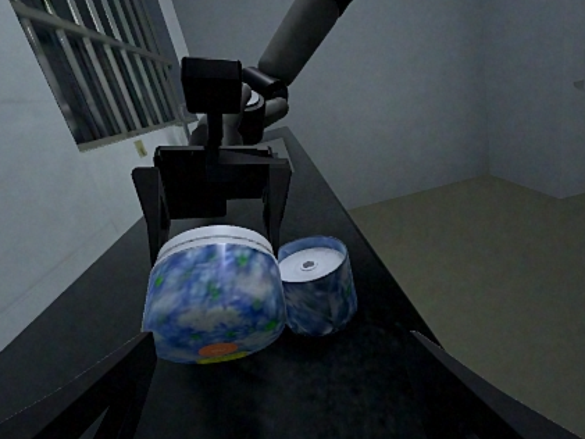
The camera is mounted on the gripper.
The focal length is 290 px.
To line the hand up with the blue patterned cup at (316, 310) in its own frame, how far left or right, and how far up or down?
Move the gripper 33 mm right and 118 mm down.
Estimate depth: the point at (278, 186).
About 239 mm.
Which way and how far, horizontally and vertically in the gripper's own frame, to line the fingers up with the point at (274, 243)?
The in-plane displacement from the gripper axis to the point at (274, 243) amounts to 6 mm left and 23 mm down.
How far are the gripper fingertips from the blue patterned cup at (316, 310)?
Distance is 195 mm.
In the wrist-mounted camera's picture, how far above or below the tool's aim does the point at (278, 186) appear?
Shift 11 mm up to line up.
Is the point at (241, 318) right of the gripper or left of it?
The answer is left.
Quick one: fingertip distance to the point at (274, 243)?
About 115 mm.
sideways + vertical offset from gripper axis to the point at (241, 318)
The alignment correction needed for the point at (241, 318) in the gripper's frame is 21 mm left and 29 mm down.
